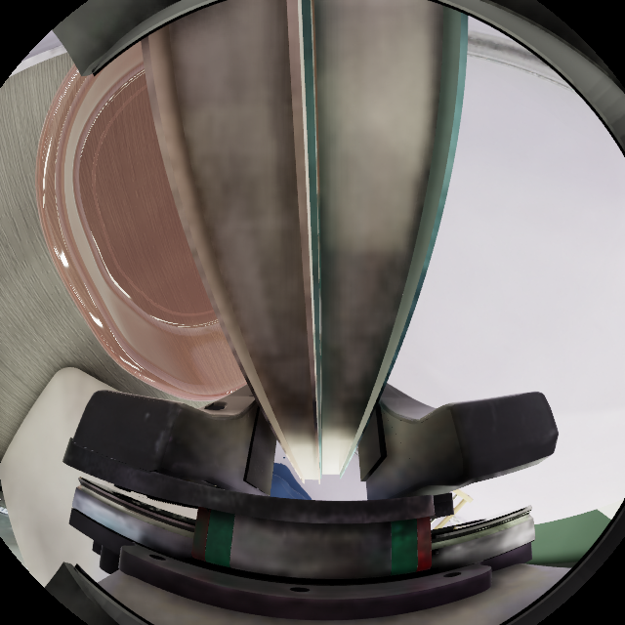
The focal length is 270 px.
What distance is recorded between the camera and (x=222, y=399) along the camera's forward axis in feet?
0.27

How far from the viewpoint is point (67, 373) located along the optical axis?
209mm

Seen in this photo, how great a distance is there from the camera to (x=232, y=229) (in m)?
0.04

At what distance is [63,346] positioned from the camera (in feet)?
0.68

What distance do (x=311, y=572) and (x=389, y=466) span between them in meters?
0.06

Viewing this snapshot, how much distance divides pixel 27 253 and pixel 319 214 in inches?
11.12

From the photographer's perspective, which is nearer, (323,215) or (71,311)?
(323,215)

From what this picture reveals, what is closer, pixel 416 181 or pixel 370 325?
pixel 416 181

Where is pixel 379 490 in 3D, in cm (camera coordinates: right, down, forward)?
(2.4, 6.4, 7.8)

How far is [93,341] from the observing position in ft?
0.78

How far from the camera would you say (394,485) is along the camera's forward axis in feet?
0.20

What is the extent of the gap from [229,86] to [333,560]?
55mm

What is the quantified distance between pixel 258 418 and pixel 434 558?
7.0 cm

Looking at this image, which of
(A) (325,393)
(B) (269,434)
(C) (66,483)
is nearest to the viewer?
(A) (325,393)

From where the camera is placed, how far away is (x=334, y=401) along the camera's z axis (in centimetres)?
8.8

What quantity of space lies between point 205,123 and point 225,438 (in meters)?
0.06

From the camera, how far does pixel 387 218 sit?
0.04m

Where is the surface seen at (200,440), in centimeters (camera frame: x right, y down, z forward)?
(-2.0, 2.3, 4.2)

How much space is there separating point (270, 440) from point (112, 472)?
9.0 cm

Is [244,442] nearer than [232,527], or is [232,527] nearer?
[232,527]

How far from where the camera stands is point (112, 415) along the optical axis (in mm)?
32

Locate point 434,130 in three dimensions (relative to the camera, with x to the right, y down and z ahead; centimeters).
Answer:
(1.7, -2.5, 2.8)

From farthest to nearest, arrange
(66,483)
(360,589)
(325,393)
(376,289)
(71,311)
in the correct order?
(71,311) > (66,483) > (325,393) > (376,289) > (360,589)
